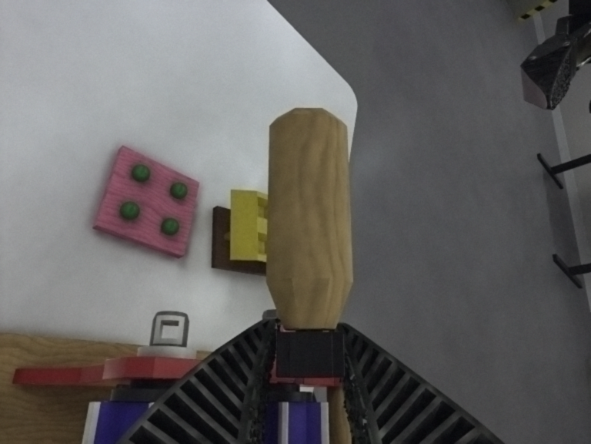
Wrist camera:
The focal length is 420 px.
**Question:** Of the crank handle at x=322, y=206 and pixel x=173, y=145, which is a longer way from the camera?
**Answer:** pixel x=173, y=145

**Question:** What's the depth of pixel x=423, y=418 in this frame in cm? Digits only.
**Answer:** 7.9

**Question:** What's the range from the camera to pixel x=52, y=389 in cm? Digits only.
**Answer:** 31.2

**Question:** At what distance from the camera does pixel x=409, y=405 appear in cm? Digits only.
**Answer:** 8.2

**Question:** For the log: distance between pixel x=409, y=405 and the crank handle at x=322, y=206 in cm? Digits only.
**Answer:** 4.3

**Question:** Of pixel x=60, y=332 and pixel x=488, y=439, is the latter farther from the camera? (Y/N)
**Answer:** N

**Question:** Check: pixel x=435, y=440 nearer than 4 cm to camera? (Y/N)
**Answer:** N

